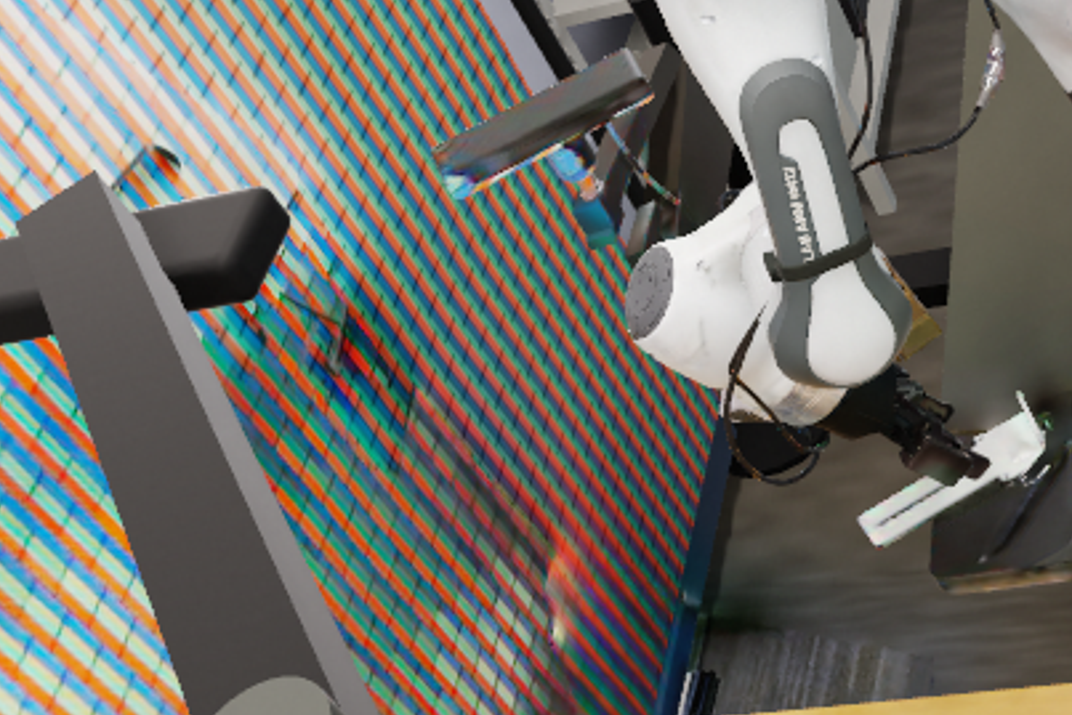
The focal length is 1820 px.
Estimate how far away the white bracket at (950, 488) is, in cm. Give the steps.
Actual size ≈ 17.1 cm
Edges: (875, 547), (1034, 423)
Size in pixels = √((1034 - 875)² + (547 - 423)²) = 202 px
Depth = focal length × actual size / size in pixels = 1820 × 17.1 / 202 = 154.1 cm
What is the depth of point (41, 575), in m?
1.414
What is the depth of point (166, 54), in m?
1.665
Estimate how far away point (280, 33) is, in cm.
183.5
